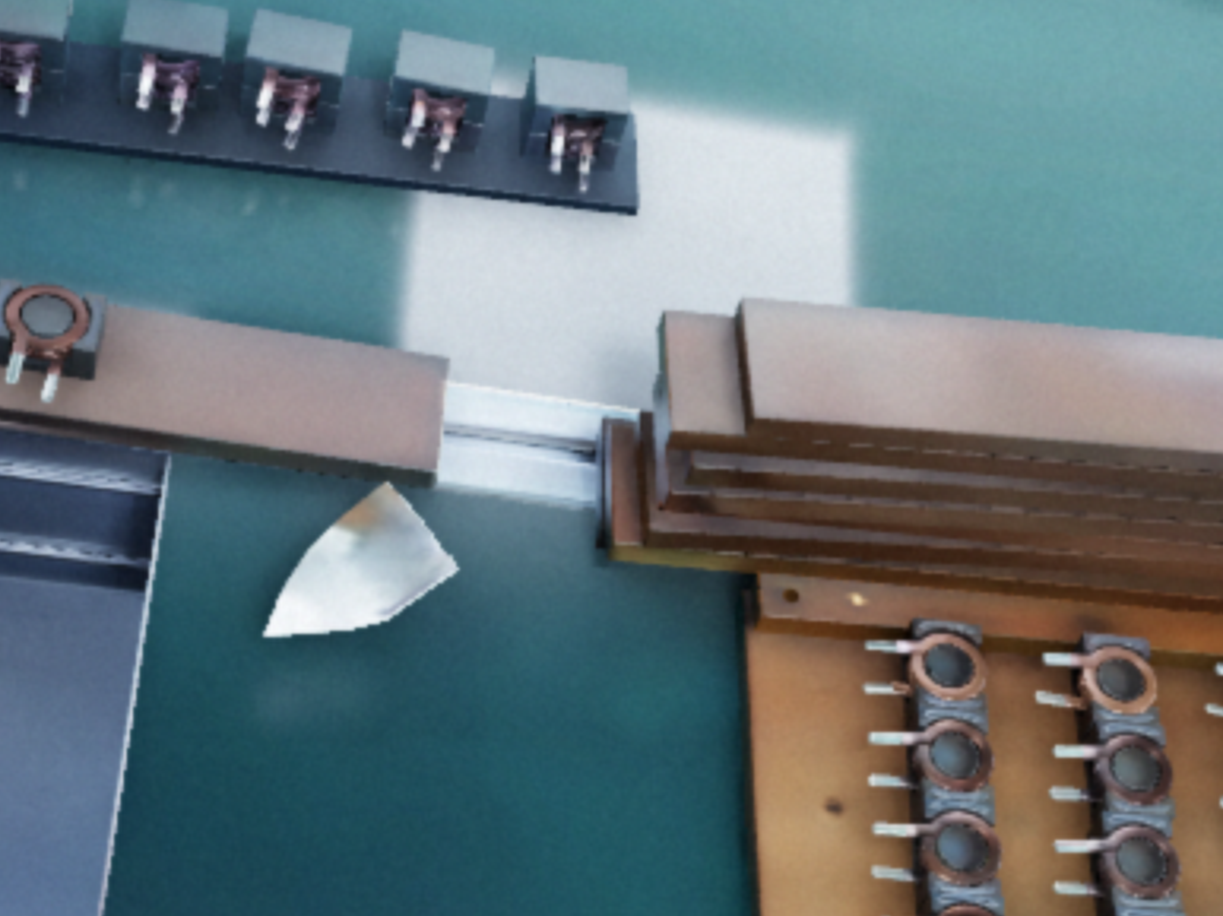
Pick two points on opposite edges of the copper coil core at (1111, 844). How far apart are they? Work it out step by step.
Actual size ≈ 3.1 cm
Opposite edges: (1105, 811), (1123, 906)
Size in the image = sqrt((1123 - 1105)^2 + (906 - 811)^2) = 97 px
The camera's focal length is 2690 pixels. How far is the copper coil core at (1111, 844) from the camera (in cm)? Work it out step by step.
Distance from the camera = focal length * actual size / size in the image = 2690 * 3.1 / 97 = 86.0 cm
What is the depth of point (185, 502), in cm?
83.8
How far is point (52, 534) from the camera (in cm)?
88.2
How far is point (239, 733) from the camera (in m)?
0.797
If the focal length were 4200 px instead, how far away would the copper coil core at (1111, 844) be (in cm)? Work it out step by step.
Distance from the camera = focal length * actual size / size in the image = 4200 * 3.1 / 97 = 134.2 cm
